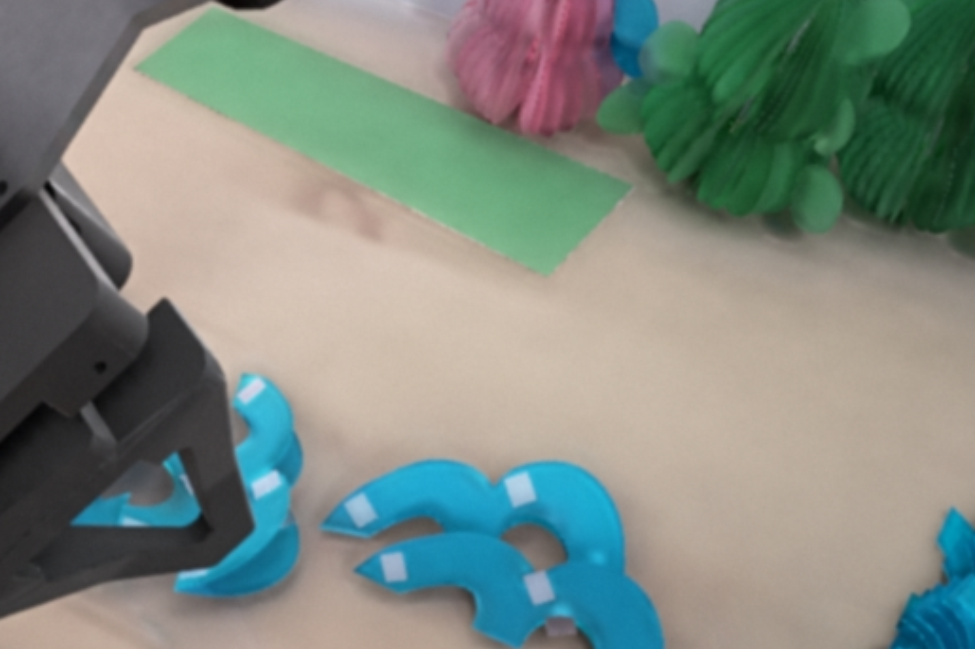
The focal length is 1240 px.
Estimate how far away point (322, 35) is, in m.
0.58
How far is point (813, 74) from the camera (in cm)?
44.1
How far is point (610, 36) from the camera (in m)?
0.49
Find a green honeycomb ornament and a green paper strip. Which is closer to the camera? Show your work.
Green honeycomb ornament: at (760, 165), depth ≈ 47.5 cm
Green paper strip: at (275, 82), depth ≈ 55.5 cm
Comparison: 47.5 < 55.5
Closer to the camera: green honeycomb ornament
